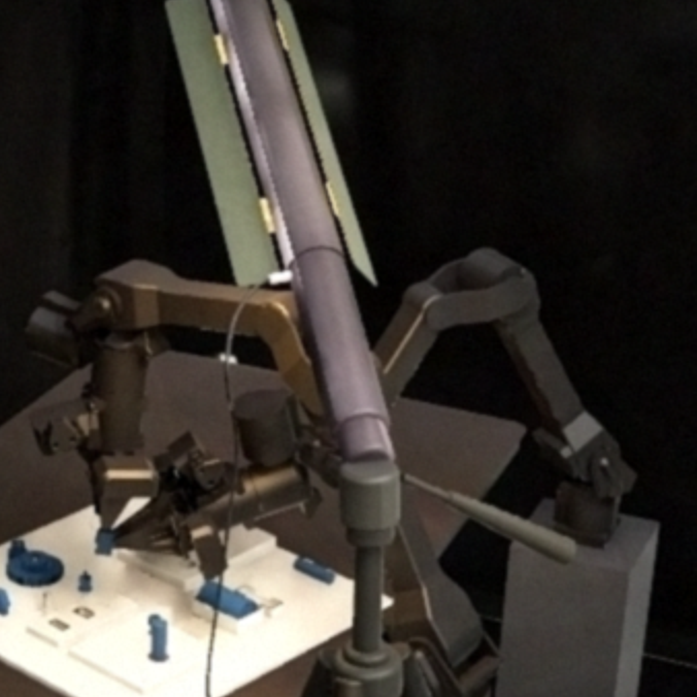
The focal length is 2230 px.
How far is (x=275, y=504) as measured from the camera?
2.31 metres

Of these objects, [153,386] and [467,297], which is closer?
[467,297]

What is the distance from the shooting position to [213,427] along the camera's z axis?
110.16 inches

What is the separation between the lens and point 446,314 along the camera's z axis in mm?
2334

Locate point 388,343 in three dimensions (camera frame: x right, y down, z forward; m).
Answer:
(0.042, -0.005, 2.341)

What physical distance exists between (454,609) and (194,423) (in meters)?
0.77

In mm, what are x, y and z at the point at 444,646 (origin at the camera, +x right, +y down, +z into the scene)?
(90, 278, 2079)

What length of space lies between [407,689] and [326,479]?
67.5 centimetres

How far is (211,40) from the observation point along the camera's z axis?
1.90 m

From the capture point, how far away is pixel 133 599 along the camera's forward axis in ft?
7.77

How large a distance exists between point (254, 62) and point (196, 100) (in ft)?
0.19

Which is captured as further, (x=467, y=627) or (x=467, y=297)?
(x=467, y=297)

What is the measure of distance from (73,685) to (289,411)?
0.36 metres

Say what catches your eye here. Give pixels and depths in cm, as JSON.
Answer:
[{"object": "light stand", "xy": [347, 396], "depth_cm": 160.6}]

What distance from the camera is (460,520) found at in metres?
2.63

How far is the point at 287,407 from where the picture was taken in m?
2.29

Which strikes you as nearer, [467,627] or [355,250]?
[355,250]

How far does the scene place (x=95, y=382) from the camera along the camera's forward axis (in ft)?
7.26
